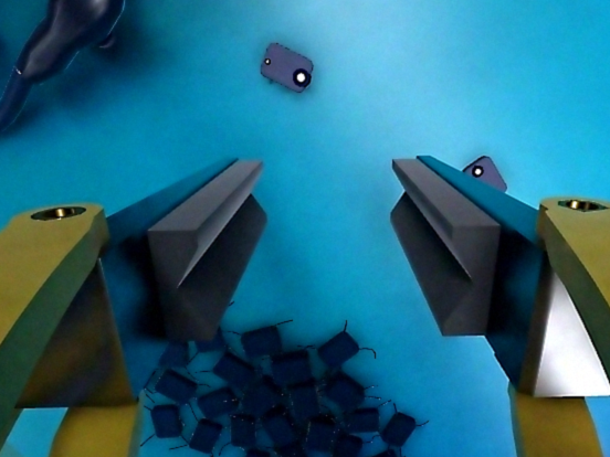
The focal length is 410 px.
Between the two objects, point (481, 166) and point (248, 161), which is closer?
point (248, 161)

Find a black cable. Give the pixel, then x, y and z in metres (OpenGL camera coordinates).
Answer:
(72, 18), at (-0.069, 0.062, -0.132)

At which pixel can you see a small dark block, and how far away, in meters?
[296, 80], 0.162 meters

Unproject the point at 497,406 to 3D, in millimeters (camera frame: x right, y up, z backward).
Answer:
(102, -95, -204)

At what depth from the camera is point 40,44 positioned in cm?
14.0

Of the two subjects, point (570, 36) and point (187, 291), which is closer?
point (187, 291)

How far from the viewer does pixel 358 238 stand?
0.18 metres

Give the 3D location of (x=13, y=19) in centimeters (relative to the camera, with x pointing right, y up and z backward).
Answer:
(-10.7, 7.7, -16.7)

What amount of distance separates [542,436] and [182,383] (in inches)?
7.36

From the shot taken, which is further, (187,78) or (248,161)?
(187,78)

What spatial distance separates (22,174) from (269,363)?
0.444 feet

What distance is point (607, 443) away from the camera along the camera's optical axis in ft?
0.68

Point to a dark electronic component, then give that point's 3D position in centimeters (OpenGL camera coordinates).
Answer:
(339,391), at (1.7, -8.0, -19.6)

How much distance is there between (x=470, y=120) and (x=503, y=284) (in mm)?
124

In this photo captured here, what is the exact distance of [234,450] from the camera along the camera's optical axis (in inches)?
8.66

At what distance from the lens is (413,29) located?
6.24 inches

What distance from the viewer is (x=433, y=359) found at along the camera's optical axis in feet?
0.65

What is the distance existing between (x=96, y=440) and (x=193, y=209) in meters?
0.04

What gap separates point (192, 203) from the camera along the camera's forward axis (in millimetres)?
80

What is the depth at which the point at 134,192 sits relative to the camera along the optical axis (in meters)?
0.18
